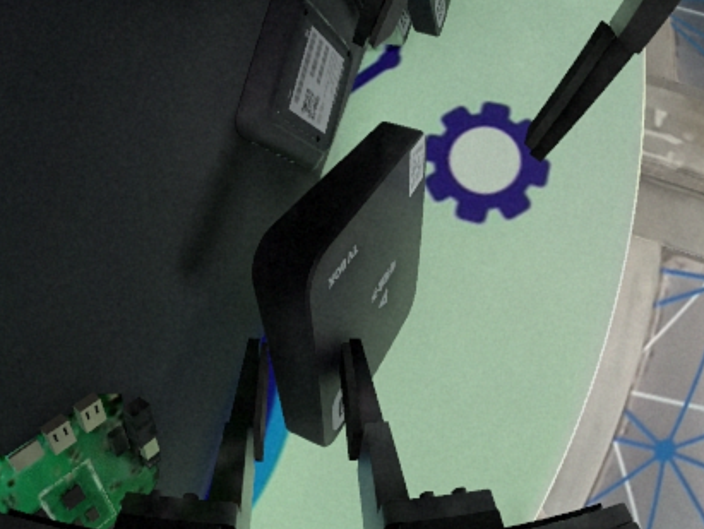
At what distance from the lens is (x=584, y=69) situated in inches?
3.81

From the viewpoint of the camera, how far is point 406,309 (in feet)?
0.80

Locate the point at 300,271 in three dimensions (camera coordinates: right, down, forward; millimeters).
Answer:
(-14, 2, 118)

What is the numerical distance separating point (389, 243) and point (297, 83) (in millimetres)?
135

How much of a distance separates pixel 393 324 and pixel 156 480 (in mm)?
185

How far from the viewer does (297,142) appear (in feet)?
0.92

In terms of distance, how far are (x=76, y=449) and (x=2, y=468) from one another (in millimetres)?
44

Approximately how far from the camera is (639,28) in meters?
0.08

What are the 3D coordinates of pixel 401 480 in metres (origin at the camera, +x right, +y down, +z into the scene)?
(0.014, 0.054, 0.102)

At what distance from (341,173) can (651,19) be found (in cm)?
10.9

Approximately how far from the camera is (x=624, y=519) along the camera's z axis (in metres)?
0.08

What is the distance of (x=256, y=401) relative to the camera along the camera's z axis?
127 millimetres

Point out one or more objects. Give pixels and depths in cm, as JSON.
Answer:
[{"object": "black box", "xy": [365, 288], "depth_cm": 16.4}]

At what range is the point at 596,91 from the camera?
0.10 meters

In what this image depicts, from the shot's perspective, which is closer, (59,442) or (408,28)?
(59,442)

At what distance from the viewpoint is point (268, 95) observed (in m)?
0.24

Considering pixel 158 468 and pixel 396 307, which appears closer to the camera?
pixel 396 307

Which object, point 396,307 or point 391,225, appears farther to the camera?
point 396,307
